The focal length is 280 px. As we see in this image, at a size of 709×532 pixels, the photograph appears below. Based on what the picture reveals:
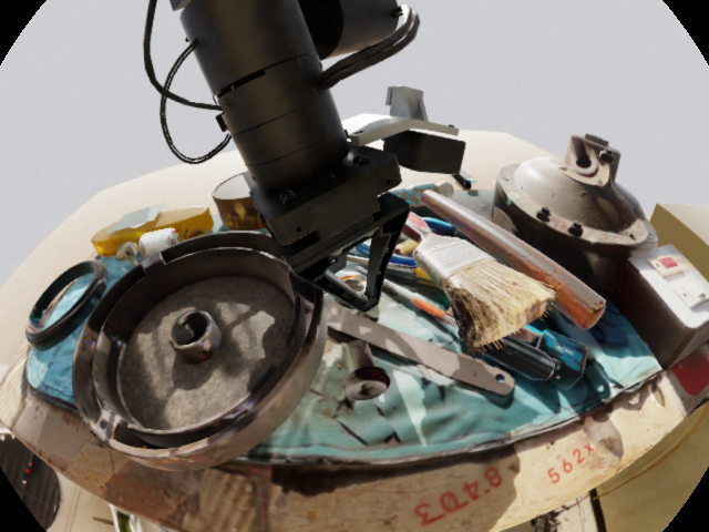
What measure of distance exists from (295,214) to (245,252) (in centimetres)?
12.0

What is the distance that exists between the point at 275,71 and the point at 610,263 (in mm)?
297

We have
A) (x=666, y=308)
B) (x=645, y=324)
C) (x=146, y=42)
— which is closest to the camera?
(x=146, y=42)

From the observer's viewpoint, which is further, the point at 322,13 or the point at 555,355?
the point at 555,355

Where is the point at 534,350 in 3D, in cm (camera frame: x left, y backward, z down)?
(-11.2, -14.4, 5.3)

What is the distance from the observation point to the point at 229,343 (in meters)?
0.17

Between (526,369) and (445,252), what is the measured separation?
104 millimetres

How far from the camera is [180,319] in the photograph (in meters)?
0.17

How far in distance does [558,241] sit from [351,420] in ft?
0.77

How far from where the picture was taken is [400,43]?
9.5 centimetres

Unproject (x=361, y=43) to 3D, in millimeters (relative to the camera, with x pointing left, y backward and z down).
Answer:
(-4, -135, -136)

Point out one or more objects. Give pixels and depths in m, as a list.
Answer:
- grey flat steel bar (424, 357): 0.170 m
- paintbrush (473, 299): 0.157 m
- dark round metal housing (250, 358): 0.161 m
- black ring (48, 339): 0.168 m
- electrical switch box (655, 284): 0.141 m

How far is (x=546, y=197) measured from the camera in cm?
23.0

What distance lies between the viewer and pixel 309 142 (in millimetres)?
118

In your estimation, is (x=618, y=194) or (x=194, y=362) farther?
(x=618, y=194)

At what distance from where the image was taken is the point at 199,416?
12.7 centimetres

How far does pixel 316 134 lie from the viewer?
0.386ft

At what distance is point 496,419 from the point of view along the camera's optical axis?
134mm
